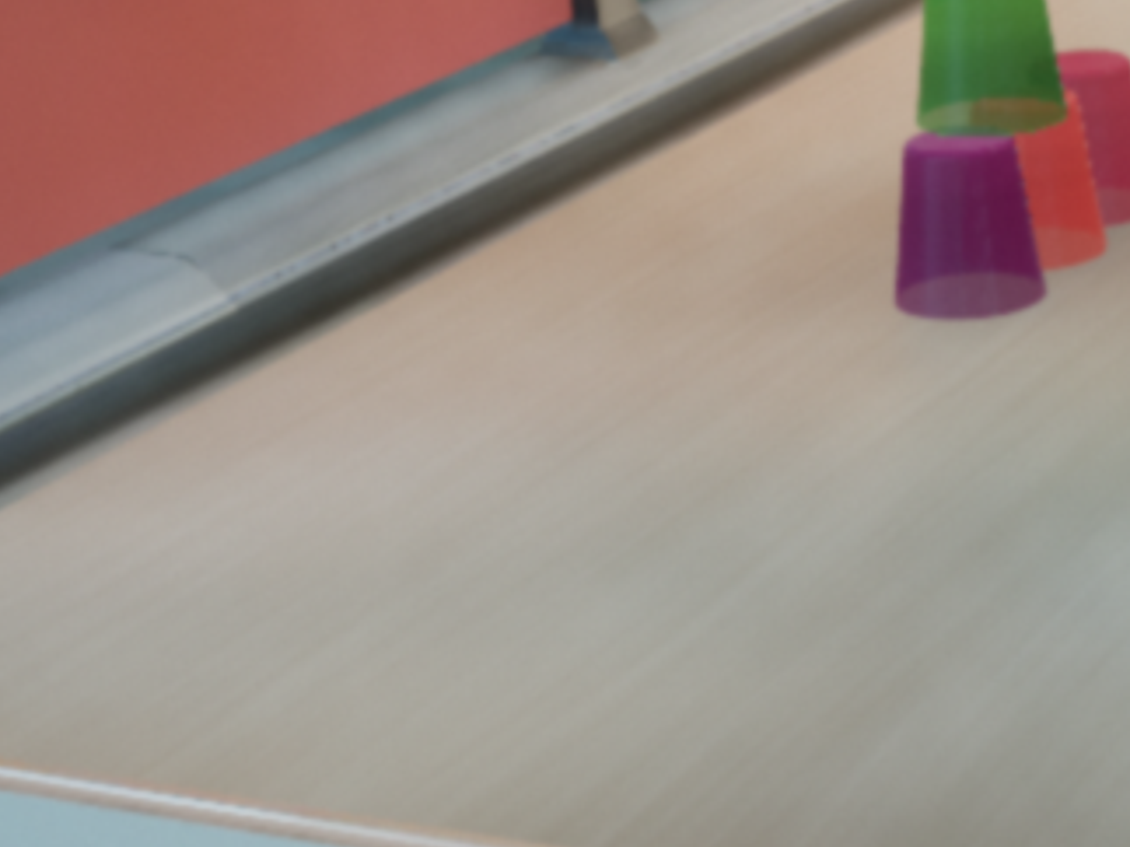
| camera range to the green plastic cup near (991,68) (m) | 1.6 |
